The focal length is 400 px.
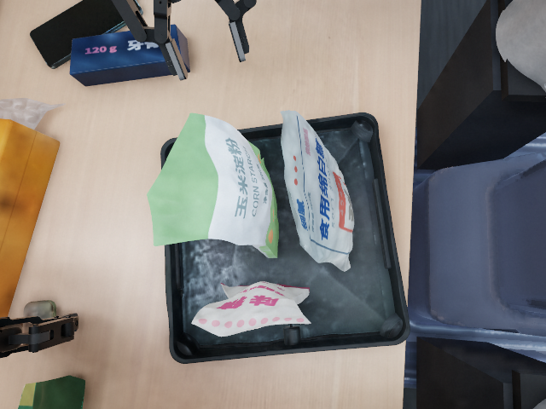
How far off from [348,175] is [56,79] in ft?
1.460

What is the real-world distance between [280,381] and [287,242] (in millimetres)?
167

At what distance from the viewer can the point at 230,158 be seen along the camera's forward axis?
395 millimetres

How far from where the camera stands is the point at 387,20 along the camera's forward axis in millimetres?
550

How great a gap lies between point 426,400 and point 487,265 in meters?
0.289

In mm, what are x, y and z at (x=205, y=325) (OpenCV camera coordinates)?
(-65, 116, 381)

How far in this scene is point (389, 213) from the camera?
467 millimetres

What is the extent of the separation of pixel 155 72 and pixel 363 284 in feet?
1.308

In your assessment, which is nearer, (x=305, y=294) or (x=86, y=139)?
(x=305, y=294)

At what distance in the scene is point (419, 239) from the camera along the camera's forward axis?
2.570 feet

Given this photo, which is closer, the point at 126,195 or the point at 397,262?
the point at 397,262

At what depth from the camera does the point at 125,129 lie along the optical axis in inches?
21.91

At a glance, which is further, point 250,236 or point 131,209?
point 131,209

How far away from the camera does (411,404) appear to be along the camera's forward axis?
1.108 m

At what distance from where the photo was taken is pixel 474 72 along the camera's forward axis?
1.921ft

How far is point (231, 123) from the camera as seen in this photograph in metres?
0.544

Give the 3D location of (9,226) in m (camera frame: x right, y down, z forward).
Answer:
(-0.339, 0.028, 0.511)

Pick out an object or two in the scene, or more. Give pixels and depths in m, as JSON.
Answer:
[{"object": "white food packet", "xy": [333, 244], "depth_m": 0.424}]
